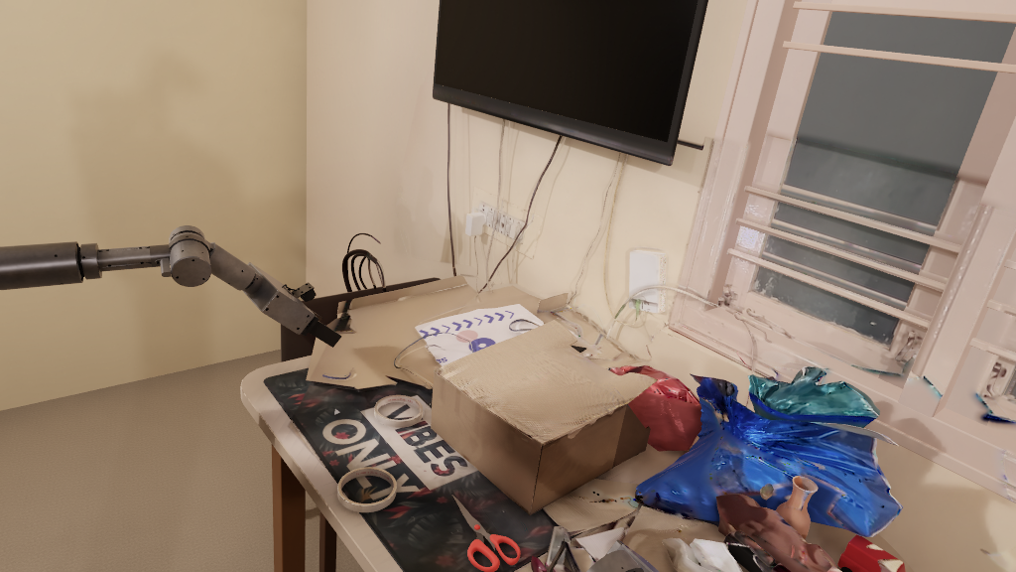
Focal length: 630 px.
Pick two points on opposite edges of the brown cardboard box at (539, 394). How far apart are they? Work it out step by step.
Physical span ≈ 28.3 cm
Edge pixels: (508, 339), (588, 481)
Apparent span = √((588 - 508)² + (481 - 339)²) = 163 px
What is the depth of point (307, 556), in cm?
172.8
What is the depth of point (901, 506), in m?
0.852
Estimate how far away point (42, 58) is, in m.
1.869
